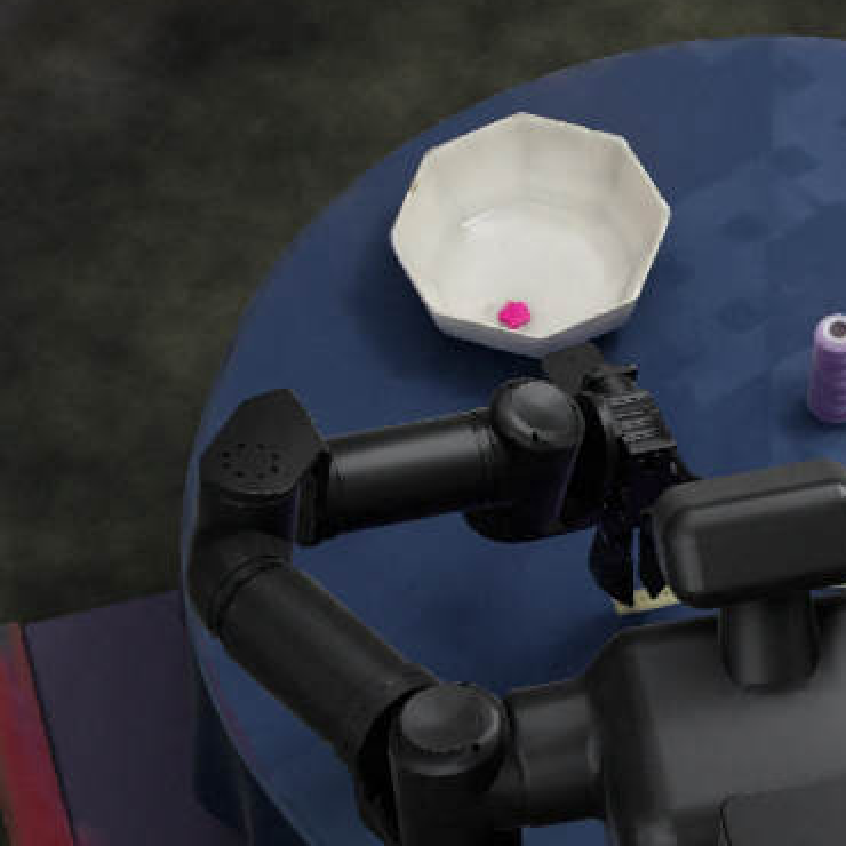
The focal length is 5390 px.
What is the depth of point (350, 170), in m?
5.70
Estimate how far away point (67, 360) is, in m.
5.56
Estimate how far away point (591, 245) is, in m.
4.67
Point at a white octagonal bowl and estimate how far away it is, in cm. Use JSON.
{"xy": [515, 202], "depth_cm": 470.0}
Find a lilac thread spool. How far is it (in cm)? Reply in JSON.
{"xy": [840, 378], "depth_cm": 450.8}
